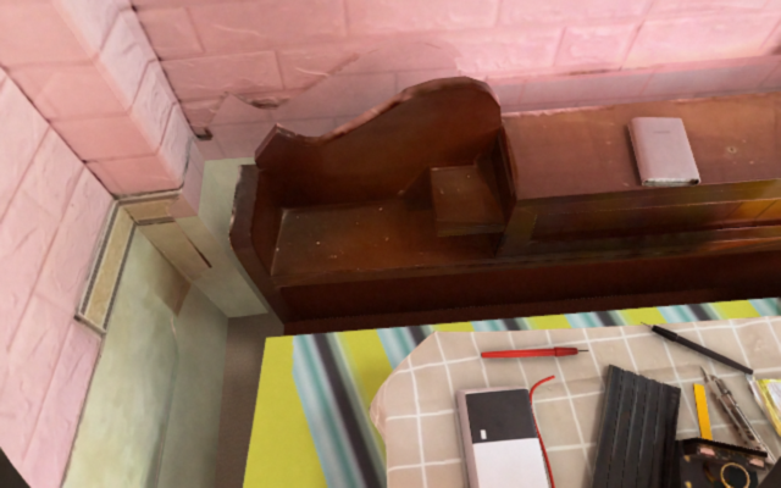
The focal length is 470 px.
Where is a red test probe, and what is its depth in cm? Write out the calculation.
Pixel: (548, 353)
Endpoints: (481, 353), (578, 351)
Size in pixels = sqrt((578 - 481)^2 + (353 - 351)^2) = 97 px
Physical size ≈ 9.9 cm
Depth = focal length * physical size / size in pixels = 470 * 9.9 / 97 = 48.0 cm
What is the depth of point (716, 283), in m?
0.94
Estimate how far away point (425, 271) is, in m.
0.74
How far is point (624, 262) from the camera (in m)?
0.81
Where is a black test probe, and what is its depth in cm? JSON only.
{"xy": [729, 361], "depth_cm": 47.4}
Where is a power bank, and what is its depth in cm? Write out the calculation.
Pixel: (659, 140)
Endpoints: (636, 159), (689, 145)
Size in pixels = sqrt((689 - 636)^2 + (159 - 145)^2) = 55 px
Physical size ≈ 6.6 cm
Depth = focal length * physical size / size in pixels = 470 * 6.6 / 55 = 56.4 cm
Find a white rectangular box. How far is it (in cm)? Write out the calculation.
Pixel: (516, 443)
Endpoints: (463, 444), (536, 434)
Size in pixels = sqrt((536 - 463)^2 + (444 - 434)^2) = 74 px
Physical size ≈ 6.8 cm
Depth = focal length * physical size / size in pixels = 470 * 6.8 / 74 = 43.2 cm
